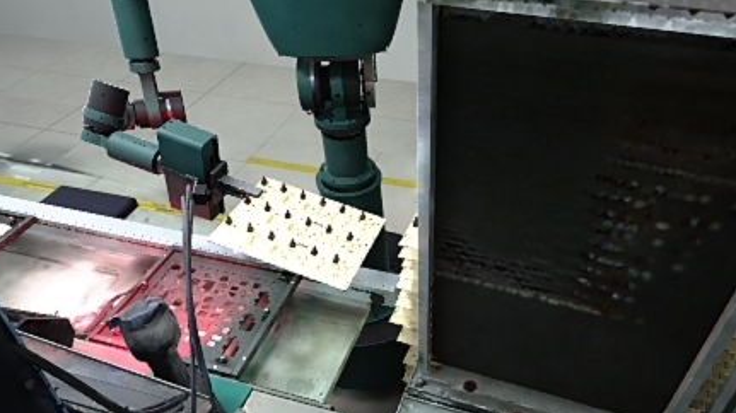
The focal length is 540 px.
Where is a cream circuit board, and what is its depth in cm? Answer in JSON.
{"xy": [255, 226], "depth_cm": 80.2}
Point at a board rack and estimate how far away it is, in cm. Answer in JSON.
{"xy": [601, 195], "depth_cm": 54.7}
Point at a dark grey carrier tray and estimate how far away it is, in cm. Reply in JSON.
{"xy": [224, 267], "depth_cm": 98.4}
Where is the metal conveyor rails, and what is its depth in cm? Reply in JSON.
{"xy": [58, 229], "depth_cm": 110.4}
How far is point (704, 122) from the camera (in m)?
0.467
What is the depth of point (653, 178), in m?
0.517
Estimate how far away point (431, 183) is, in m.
0.588
